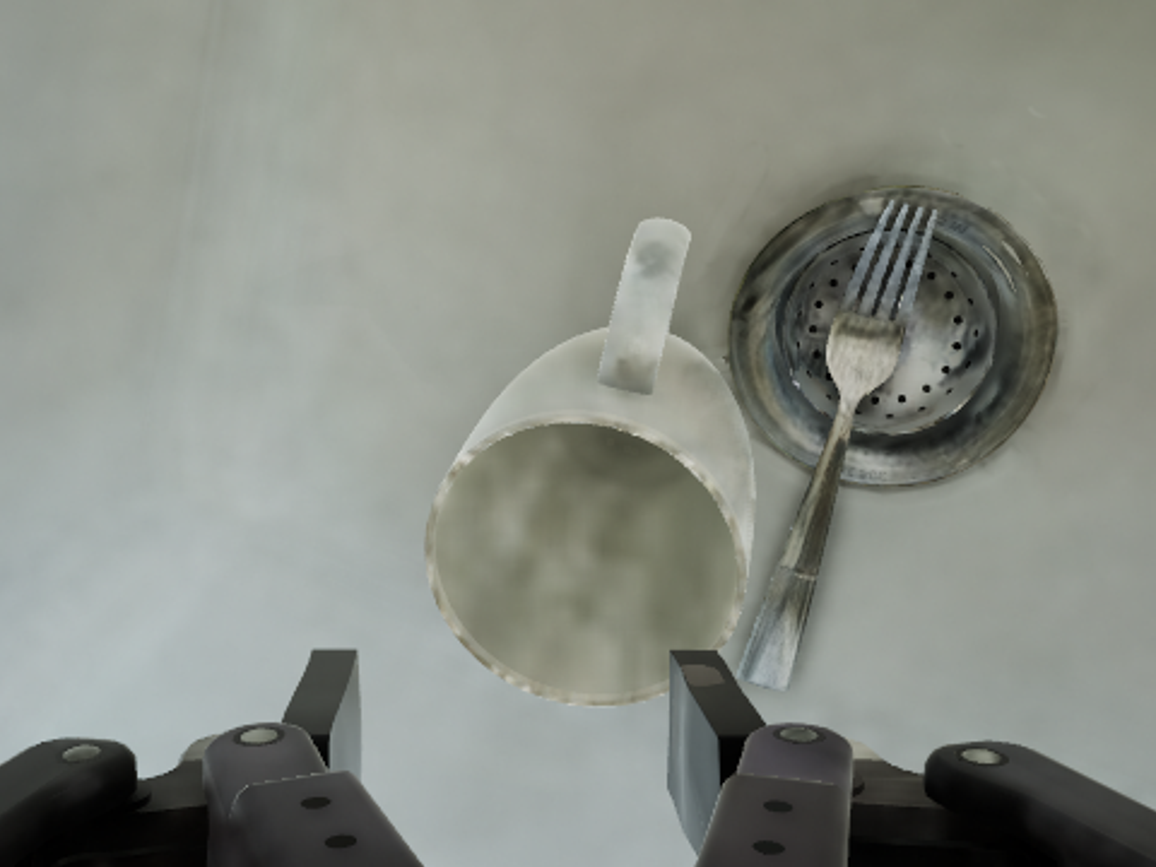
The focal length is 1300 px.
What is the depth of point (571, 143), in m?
0.477
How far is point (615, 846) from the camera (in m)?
0.474
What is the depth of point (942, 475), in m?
0.490
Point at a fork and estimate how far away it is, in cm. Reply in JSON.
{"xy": [853, 372], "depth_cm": 49.3}
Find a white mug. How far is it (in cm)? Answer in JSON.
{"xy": [562, 468], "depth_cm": 49.9}
